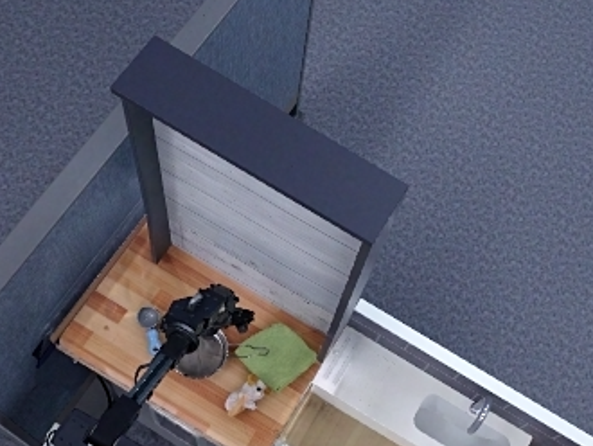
Where along the depth axis is pixel (462, 54), counting from the camera? No need to be exact. Say it as you would aloud. two hundred forty-nine centimetres
Where along the depth axis is the green cloth located at (288, 365), counting from the camera? No need to be exact. Say it as you would aloud. one hundred fifty centimetres
Where along the depth axis is pixel (408, 130), counting from the camera? No need to be exact. Say it as you would aloud. two hundred thirty-nine centimetres
